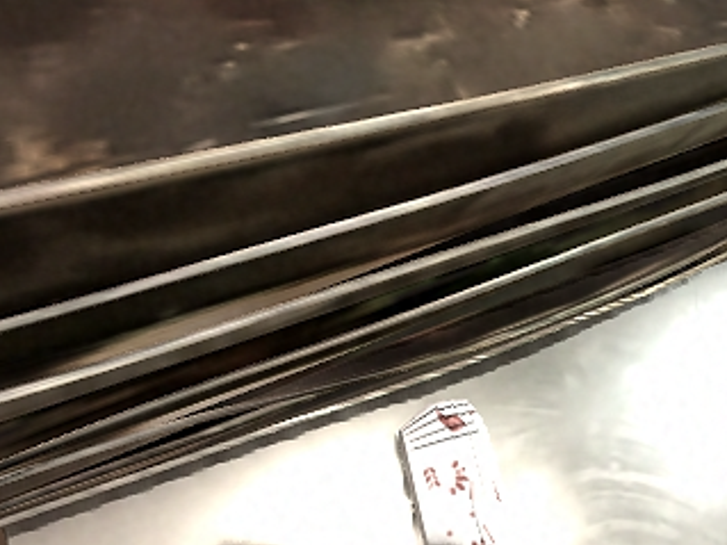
Operator: camera to the spot at (700,411) distance pls
Robot: That's 39.4 cm.
Operator: depth of the spot at (199,368)
Robot: Roughly 29.4 cm from the viewpoint.
Operator: How far is the spot at (693,457) from where the picture was taken?
Robot: It's roughly 37.6 cm from the lens.
Operator: depth of the spot at (192,363)
Robot: Depth: 29.5 cm.
Operator: Camera-wise, the spot at (507,23) or the spot at (684,108), which is closer?
Robot: The spot at (684,108) is nearer the lens.
Operator: Depth of the spot at (62,28) from the viewer?
Robot: Close to 24.1 cm.
Operator: Can you measure the spot at (199,368) to the spot at (684,108)?
Robot: roughly 26.1 cm
